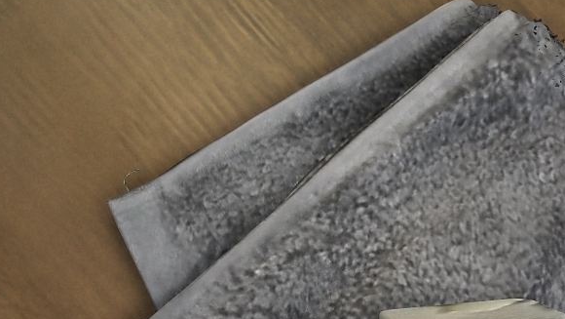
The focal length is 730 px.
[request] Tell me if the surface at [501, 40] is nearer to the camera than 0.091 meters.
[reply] no
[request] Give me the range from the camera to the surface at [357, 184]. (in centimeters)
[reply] ~19.1 centimeters
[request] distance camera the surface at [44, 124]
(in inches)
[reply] ~8.2 inches
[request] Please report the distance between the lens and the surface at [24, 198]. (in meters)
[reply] ~0.204 meters
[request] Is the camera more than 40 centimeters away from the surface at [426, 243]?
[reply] no
